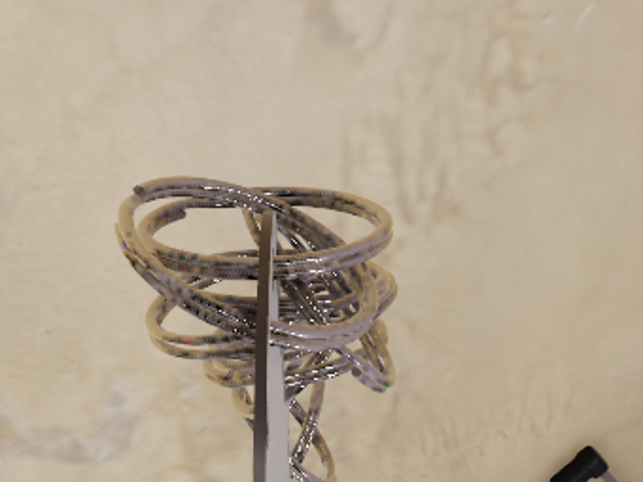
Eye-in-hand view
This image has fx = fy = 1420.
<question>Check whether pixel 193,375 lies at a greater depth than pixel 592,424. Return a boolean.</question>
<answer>False</answer>
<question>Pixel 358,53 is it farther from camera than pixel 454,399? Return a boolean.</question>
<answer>False</answer>
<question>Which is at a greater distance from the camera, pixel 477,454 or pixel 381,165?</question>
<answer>Pixel 477,454 is further.</answer>
